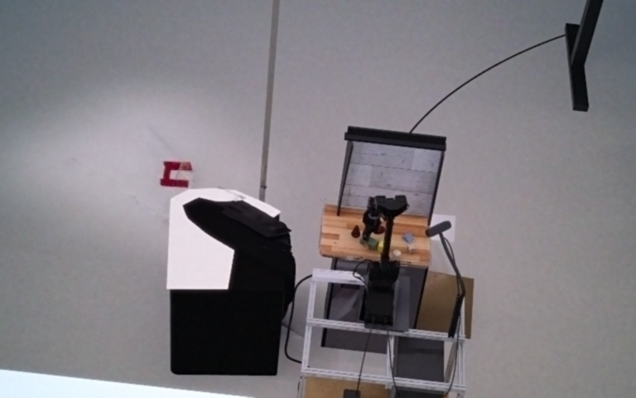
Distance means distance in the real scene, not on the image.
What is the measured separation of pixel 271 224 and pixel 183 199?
14.21 inches

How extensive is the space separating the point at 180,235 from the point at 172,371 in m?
0.540

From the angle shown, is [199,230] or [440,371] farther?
[199,230]

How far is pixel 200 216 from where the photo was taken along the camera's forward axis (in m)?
4.612

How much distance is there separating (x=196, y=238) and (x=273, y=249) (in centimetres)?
28.7

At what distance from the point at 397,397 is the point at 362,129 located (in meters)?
0.927

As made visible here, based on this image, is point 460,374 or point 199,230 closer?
point 460,374

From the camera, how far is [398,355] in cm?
427.9

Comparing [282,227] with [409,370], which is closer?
[409,370]

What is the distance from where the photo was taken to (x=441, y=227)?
4115 millimetres

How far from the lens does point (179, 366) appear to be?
4694mm

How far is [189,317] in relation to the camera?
4497 mm

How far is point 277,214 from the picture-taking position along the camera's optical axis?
4.681 m

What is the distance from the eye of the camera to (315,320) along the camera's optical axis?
13.984 feet

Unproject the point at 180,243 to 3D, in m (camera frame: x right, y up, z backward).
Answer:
(-0.494, -0.160, -4.539)

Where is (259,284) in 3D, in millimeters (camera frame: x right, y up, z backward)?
(-205, -302, -4434)

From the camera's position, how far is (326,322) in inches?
167.44
